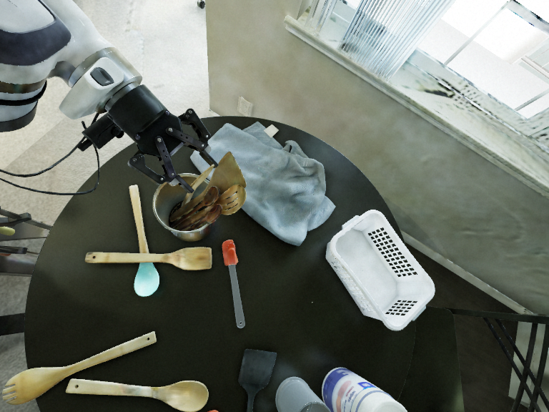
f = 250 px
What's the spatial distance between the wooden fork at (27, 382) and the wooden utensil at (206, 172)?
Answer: about 60.5 cm
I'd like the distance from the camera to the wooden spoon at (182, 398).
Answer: about 59.4 cm
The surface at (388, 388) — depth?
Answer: about 70.6 cm
